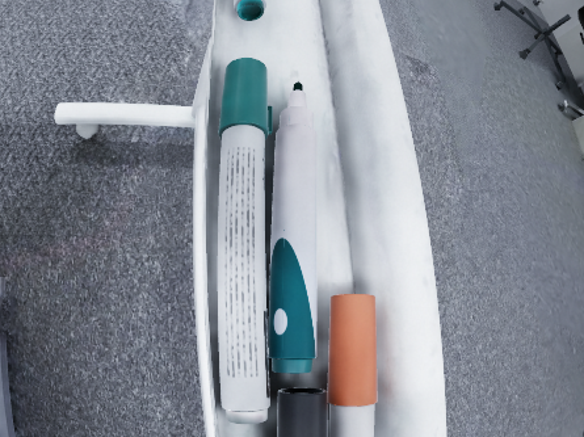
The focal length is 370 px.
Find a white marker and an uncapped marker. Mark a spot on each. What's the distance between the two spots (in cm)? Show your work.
White marker: pixel (243, 322), depth ≈ 11.9 cm
Uncapped marker: pixel (299, 351), depth ≈ 12.5 cm
Difference in the image plane ≈ 2.1 cm
Depth difference = 12.5 - 11.9 = 0.6 cm
Straight-line distance = sqrt(difference in the image plane^2 + depth difference^2) = sqrt(2.1^2 + 0.6^2) = 2.2 cm
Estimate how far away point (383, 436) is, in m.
0.144
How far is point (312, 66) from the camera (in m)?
0.174
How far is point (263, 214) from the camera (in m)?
0.132
